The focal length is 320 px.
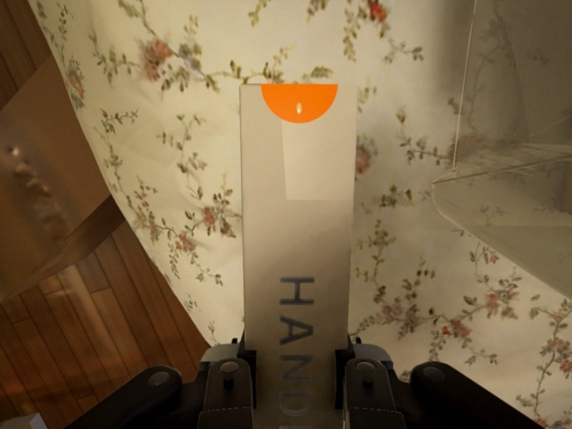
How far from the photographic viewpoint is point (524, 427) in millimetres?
73

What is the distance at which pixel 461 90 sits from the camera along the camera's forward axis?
0.309 metres

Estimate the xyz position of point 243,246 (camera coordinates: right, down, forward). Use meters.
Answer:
(-0.013, 0.010, 0.099)

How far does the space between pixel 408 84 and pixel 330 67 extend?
0.255 ft

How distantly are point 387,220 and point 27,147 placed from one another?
2.567 feet

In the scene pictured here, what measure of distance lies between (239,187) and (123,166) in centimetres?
14.5

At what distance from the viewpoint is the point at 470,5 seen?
298 millimetres

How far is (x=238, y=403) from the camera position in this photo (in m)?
0.082

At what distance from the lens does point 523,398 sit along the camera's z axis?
1.220ft

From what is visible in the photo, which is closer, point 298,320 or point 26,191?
point 298,320

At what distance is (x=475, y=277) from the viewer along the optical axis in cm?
35.4

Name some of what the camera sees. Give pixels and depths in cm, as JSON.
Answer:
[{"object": "long box", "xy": [314, 226], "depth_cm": 9.8}]

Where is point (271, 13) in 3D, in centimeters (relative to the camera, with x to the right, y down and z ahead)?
(-1.4, -19.3, 30.7)

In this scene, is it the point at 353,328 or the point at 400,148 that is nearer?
the point at 400,148

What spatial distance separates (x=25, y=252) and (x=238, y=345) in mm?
879

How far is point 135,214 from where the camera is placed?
410 millimetres

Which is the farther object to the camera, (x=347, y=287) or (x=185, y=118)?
(x=185, y=118)

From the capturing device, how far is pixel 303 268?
3.96 inches
